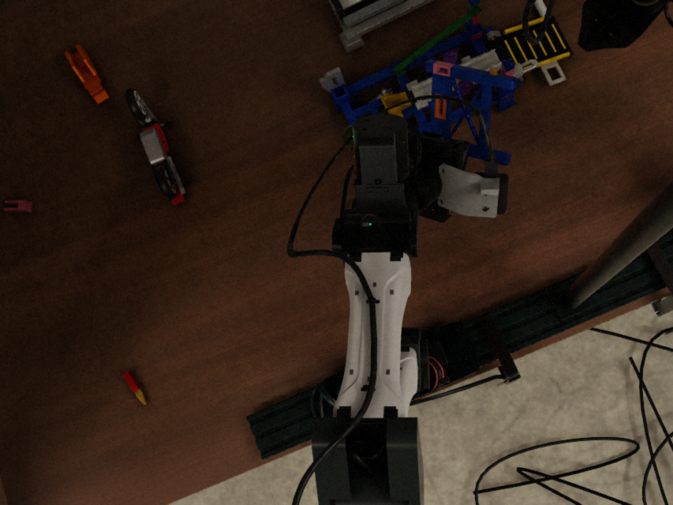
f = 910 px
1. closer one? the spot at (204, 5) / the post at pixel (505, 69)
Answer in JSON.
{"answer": "post at pixel (505, 69)"}
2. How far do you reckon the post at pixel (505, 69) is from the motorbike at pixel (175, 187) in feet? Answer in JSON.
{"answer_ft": 1.6}
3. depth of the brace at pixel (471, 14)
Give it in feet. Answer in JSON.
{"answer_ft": 3.8}
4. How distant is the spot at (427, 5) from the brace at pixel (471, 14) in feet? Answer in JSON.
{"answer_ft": 0.5}
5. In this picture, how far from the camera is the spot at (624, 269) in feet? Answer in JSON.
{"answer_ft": 3.8}
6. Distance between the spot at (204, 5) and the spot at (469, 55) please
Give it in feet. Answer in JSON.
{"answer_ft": 1.3}
